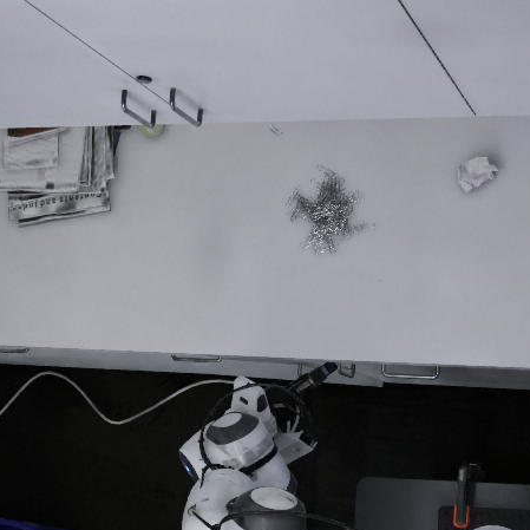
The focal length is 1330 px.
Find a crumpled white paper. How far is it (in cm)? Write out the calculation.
Position in the image: (468, 178)
Endpoints: (458, 181), (489, 165)
Size in the image = √((489 − 458)² + (181 − 165)²) = 35 px
Physical size ≈ 6.2 cm
Depth = focal length × physical size ÷ size in the image = 1330 × 6.2 ÷ 35 = 235.6 cm
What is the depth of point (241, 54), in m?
1.656
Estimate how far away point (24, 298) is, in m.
2.579
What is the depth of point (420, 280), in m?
2.308
